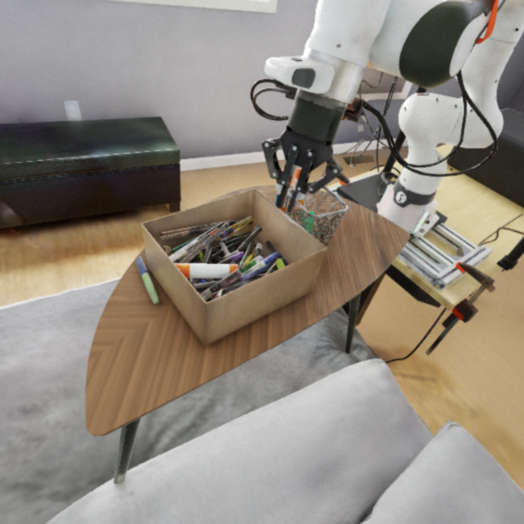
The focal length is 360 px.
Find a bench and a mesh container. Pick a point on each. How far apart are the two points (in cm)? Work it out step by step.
Bench: pixel (75, 177), depth: about 182.4 cm
Mesh container: pixel (319, 236), depth: about 71.1 cm
Difference in the image plane: about 115.1 cm
Depth difference = 182.4 - 71.1 = 111.3 cm
Total distance = sqrt(difference in the image plane^2 + depth difference^2) = sqrt(115.1^2 + 111.3^2) = 160.1 cm
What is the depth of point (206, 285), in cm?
58.2
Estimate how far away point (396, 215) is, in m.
1.095
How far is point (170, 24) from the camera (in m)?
1.933
